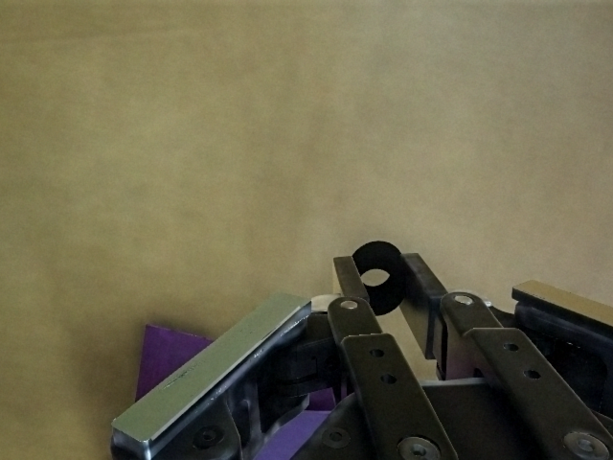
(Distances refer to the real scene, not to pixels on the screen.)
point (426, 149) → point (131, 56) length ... 13.2 cm
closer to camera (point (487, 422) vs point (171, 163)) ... point (487, 422)
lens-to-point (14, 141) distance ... 19.8 cm
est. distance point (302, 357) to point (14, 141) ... 17.0 cm
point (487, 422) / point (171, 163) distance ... 16.2 cm
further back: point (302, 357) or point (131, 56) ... point (131, 56)
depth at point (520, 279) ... 21.5 cm
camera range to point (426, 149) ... 19.8 cm
